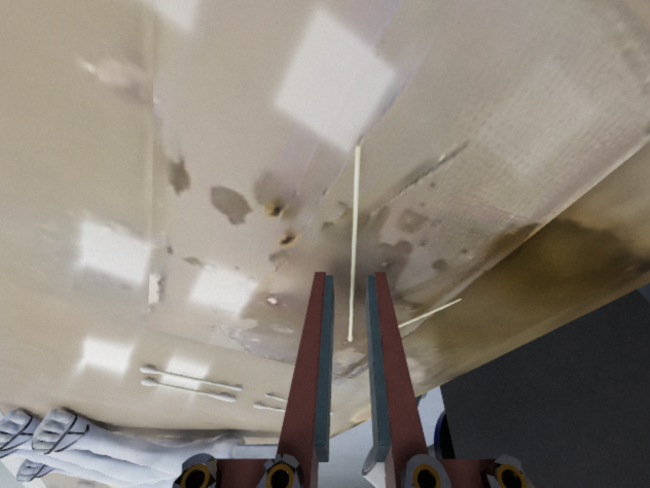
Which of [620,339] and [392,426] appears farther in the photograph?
[620,339]

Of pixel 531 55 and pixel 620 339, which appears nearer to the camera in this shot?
pixel 531 55

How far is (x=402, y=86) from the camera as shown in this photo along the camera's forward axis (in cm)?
8.2

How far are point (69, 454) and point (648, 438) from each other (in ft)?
1.667

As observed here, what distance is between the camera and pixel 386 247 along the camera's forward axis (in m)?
0.119

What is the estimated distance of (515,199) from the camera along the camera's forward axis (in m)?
0.101

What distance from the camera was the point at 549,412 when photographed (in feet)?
0.807

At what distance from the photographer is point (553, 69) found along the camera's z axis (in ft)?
0.249

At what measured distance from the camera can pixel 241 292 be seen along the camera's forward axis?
5.70 inches

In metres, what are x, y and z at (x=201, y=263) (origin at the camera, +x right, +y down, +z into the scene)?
(-0.054, 0.009, 0.133)

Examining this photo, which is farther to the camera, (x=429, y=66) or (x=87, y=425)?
(x=87, y=425)

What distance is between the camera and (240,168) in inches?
4.00

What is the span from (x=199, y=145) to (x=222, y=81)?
22 millimetres

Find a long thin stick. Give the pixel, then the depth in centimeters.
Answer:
[355, 203], 10.5 centimeters

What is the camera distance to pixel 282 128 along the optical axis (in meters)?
0.092

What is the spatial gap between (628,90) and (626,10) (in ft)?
0.066

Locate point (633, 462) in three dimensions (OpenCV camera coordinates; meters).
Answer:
(0.222, 0.157, 0.182)

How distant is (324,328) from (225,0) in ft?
0.298
